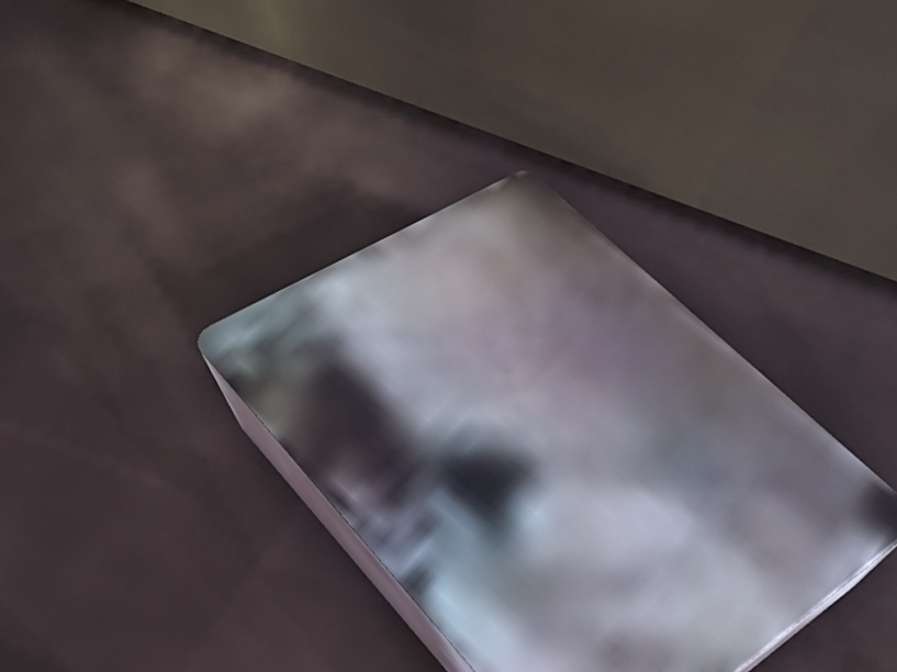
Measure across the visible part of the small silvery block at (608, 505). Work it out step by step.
Actual span ≈ 9.7 cm
Edge pixels: (383, 239), (748, 671)
Span in the image = √((748 - 383)² + (671 - 239)²) = 566 px
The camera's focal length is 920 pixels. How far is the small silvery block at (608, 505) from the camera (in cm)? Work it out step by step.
Depth = focal length × actual span / span in the image = 920 × 9.7 / 566 = 15.8 cm
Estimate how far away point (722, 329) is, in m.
0.20
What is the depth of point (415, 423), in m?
0.16
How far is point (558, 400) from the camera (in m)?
0.16
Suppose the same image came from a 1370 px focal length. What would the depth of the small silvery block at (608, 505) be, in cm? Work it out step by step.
Depth = focal length × actual span / span in the image = 1370 × 9.7 / 566 = 23.5 cm
